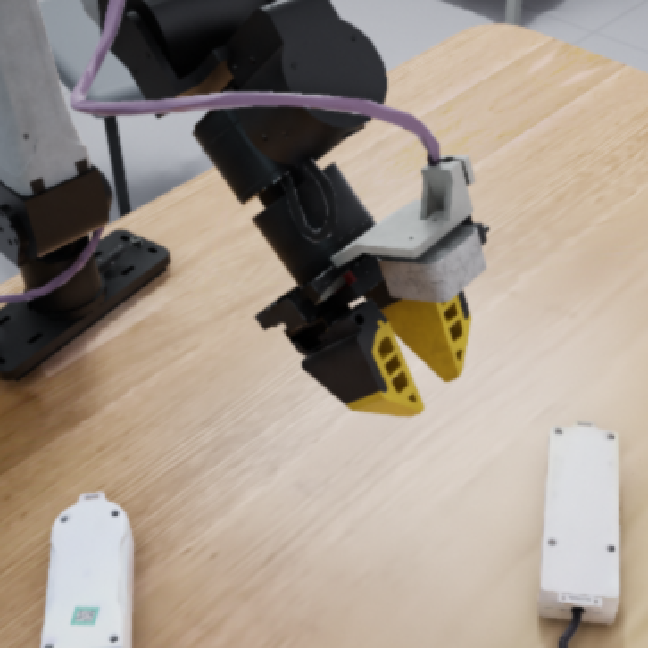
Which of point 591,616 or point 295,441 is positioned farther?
point 295,441

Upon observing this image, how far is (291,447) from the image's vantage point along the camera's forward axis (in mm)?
879

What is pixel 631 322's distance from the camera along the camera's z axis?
38.12 inches

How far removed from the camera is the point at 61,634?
2.371ft

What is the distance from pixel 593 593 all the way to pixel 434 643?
4.38 inches

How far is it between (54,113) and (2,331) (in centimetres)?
21.3

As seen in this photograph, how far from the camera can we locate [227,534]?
32.17 inches

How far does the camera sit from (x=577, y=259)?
1041 millimetres

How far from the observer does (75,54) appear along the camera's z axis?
6.567 ft

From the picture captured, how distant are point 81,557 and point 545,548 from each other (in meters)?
0.315

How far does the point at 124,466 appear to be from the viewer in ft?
2.873

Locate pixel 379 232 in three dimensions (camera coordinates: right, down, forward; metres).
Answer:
(0.029, -0.047, 0.581)

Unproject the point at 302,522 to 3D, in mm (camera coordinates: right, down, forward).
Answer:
(-15, 146, 821)

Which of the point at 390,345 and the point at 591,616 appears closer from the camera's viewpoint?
the point at 390,345

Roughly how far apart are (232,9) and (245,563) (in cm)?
38.6

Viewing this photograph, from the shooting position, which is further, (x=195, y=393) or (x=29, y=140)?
(x=195, y=393)

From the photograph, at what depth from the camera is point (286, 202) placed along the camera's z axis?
0.609 metres

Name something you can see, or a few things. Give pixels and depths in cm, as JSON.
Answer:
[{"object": "white power strip", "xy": [104, 536], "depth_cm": 78.2}]
